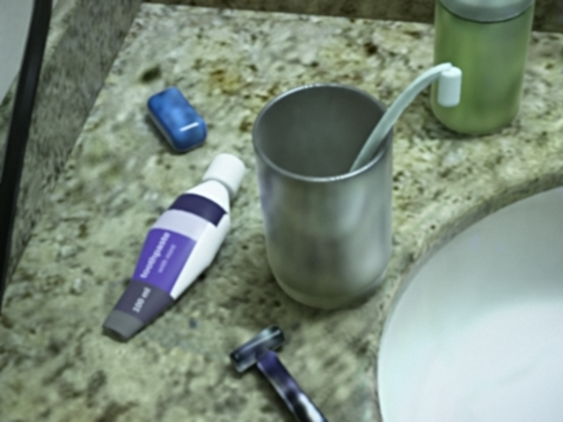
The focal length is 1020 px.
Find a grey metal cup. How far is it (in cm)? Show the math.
Position in the image: (325, 257)
Endpoints: (322, 82), (322, 308)
Apparent size = 308 - 82 = 226 px
Physical size ≈ 13.0 cm
Distance = focal length · physical size / apparent size = 1020 · 13.0 / 226 = 58.7 cm
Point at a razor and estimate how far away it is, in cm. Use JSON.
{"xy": [266, 342], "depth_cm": 56.9}
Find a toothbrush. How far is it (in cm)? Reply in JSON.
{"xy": [453, 74], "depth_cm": 47.2}
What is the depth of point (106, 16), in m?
0.733
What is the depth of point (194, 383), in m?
0.570
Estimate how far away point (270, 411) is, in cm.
55.5
